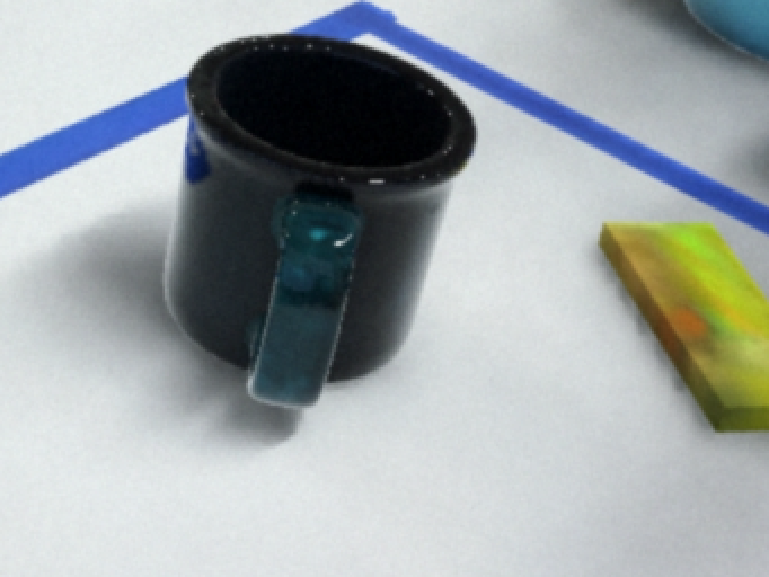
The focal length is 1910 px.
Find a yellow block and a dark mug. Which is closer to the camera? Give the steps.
Yellow block: at (765, 357), depth: about 73.3 cm
Dark mug: at (264, 233), depth: about 65.6 cm
Comparison: 65.6 < 73.3
Closer to the camera: dark mug
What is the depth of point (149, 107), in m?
0.844
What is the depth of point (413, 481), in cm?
65.6
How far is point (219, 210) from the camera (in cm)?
66.4
